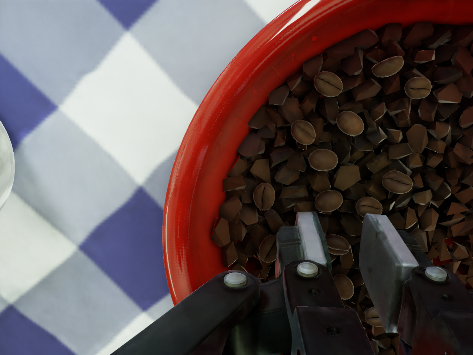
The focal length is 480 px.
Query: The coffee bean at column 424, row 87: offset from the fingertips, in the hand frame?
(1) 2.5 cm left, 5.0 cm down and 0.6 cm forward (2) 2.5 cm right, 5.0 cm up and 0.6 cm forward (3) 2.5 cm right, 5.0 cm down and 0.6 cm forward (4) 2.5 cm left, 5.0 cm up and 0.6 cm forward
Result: 2
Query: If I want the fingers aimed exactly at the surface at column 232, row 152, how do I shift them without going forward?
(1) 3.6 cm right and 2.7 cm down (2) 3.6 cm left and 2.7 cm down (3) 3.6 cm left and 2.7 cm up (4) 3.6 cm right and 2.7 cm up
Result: 3
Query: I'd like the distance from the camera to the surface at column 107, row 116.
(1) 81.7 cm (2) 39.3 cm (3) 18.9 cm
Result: 3
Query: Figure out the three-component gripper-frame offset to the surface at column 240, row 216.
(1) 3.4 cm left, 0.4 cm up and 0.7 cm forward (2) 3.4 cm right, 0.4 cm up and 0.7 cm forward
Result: 1
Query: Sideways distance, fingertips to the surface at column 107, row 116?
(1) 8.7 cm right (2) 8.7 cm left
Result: 2
